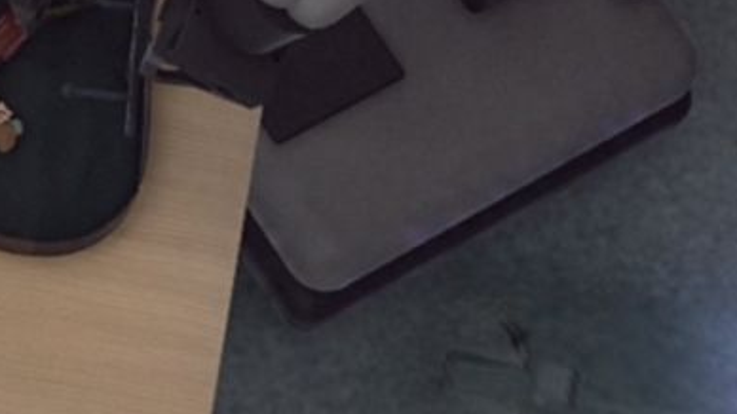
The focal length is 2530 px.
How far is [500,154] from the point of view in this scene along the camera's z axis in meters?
2.429

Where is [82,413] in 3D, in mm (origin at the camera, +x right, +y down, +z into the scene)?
(-200, 144, 1764)

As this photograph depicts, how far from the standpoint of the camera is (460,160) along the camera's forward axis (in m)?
2.417

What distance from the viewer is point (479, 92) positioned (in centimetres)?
244.8

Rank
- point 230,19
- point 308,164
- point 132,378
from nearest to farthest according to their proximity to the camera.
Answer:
point 230,19 < point 132,378 < point 308,164

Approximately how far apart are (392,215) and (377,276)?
93 millimetres

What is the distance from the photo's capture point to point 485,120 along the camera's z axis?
2437 millimetres

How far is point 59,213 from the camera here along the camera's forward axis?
181.4cm

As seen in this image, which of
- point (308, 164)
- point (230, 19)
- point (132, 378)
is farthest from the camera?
point (308, 164)

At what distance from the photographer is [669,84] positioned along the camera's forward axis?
8.219 feet

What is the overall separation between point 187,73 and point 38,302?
15.43 inches

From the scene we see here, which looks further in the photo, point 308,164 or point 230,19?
point 308,164

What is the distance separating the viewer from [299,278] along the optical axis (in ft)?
7.869

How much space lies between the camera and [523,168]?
2.445m

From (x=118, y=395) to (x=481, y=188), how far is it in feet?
2.386

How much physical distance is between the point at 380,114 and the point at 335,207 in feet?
0.354

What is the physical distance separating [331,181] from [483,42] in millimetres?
216

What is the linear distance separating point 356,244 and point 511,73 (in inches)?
9.43

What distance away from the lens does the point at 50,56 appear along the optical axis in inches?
73.23

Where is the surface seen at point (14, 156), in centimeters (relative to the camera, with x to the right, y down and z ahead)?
(-25.6, -3.7, 182.5)

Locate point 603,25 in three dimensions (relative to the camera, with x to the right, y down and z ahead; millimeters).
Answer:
(229, -177, 2499)

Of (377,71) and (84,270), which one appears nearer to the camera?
(84,270)

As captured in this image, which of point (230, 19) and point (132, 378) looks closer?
point (230, 19)
